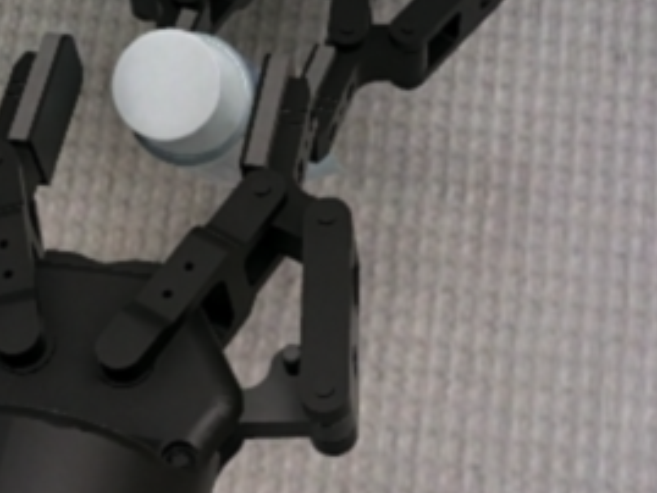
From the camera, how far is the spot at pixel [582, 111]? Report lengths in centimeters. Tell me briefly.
The depth of the spot at pixel [582, 111] is 79.0 cm.
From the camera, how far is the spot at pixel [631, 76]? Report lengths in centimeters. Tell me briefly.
The depth of the spot at pixel [631, 76] is 79.8 cm.
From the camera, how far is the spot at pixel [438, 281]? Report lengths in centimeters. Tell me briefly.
The depth of the spot at pixel [438, 281] is 75.6 cm.
